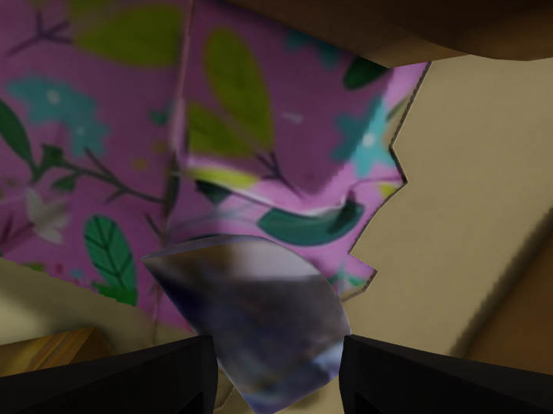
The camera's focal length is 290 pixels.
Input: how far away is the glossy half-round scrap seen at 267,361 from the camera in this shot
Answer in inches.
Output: 2.8
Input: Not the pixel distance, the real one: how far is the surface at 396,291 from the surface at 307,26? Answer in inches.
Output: 3.7
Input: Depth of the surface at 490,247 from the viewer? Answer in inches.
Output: 4.0
